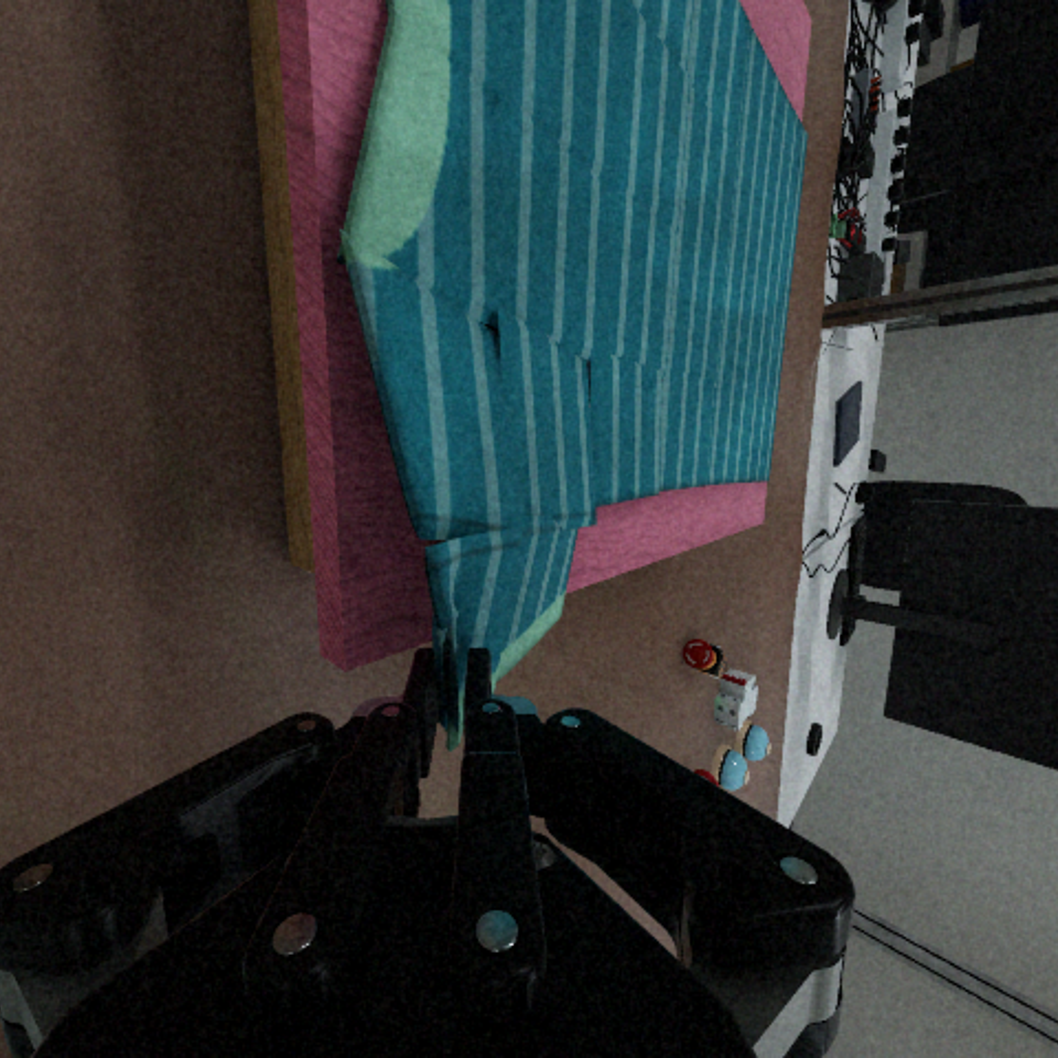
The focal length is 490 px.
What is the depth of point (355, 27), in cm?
15.1
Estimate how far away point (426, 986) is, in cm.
6.0
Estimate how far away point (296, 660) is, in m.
0.263
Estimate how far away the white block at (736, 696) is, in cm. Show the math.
Actual size ~ 8.6 cm
Edge pixels: (727, 726), (745, 672)
Size in the image = sqrt((745 - 727)**2 + (726 - 672)**2) = 57 px
Depth = focal length * actual size / size in the image = 490 * 8.6 / 57 = 73.9 cm
